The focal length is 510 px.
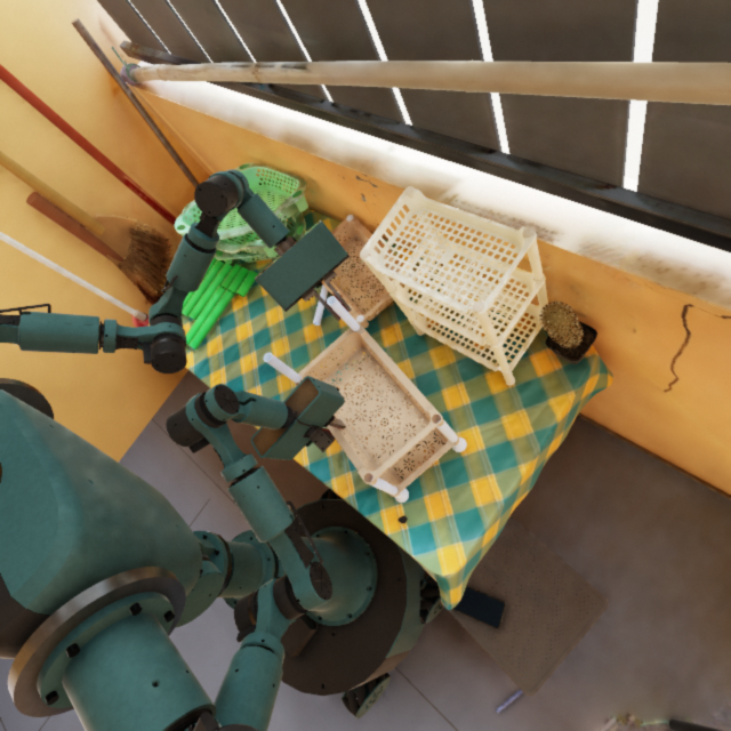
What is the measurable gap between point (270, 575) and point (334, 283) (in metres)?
0.689

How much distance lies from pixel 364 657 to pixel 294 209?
1.141 m

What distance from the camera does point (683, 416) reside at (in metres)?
1.092

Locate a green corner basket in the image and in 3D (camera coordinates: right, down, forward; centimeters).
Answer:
(298,199), at (-16.1, -40.1, 123.8)

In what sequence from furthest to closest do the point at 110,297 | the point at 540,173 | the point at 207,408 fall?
the point at 110,297 > the point at 540,173 > the point at 207,408

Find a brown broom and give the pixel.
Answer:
(141, 251)

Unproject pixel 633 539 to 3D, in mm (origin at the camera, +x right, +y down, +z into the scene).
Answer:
(733, 477, 1406)

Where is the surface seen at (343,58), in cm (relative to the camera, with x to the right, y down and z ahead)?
(-3.9, -53.4, 89.4)

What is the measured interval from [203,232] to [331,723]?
57.19 inches

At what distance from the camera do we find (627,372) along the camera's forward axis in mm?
1078

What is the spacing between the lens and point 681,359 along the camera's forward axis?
88.5 centimetres

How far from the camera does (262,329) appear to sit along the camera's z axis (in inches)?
52.62

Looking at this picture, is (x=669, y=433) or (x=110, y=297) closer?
(x=669, y=433)

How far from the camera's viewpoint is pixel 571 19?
1.852 ft

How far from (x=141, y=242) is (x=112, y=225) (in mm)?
111

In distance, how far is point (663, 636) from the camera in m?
1.304

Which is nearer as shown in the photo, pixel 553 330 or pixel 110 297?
pixel 553 330

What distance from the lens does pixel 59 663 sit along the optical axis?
0.463 m

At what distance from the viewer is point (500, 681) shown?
1.400 m

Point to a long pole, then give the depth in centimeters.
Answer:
[519, 77], 58.6 centimeters

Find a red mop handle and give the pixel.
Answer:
[160, 208]
